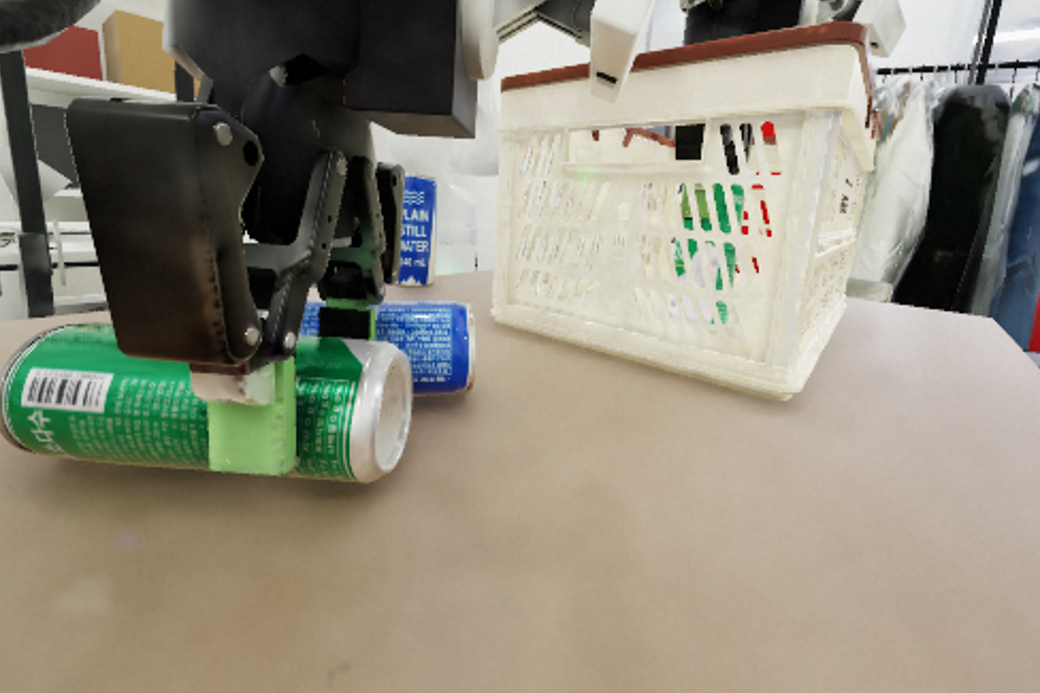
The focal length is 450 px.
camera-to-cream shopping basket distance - 329 millimetres.
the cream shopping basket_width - 209 millimetres.
